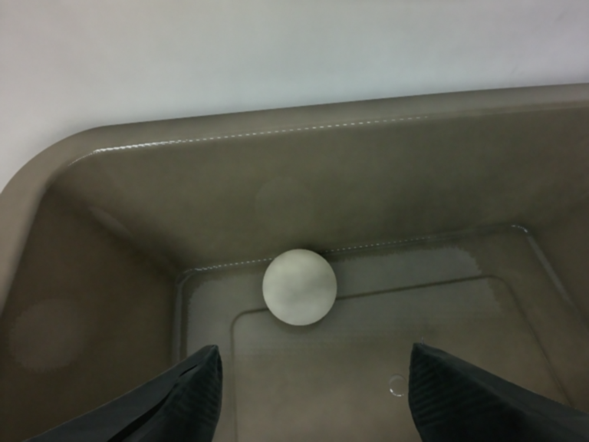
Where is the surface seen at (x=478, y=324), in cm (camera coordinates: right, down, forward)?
(10.8, 6.1, 16.6)

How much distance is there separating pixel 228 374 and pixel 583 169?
0.229 m

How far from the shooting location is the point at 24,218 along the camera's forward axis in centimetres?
9.7

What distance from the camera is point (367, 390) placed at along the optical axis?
14.9cm

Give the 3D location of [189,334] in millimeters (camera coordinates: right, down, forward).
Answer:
(-60, 65, 162)

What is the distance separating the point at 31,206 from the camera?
0.326 ft

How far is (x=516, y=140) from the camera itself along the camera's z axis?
0.142 m

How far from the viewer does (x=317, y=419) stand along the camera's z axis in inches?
5.63

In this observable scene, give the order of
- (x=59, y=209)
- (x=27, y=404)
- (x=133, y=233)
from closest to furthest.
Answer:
1. (x=27, y=404)
2. (x=59, y=209)
3. (x=133, y=233)

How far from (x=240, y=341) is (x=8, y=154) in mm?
139

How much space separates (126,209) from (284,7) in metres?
0.107

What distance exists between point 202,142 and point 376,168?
3.26 inches

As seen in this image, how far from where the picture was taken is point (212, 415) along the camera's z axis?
0.077 metres

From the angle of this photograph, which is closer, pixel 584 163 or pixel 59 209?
pixel 59 209

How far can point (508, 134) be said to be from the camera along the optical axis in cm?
13.8

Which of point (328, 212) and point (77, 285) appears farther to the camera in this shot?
point (328, 212)

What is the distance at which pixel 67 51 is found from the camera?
0.092 meters
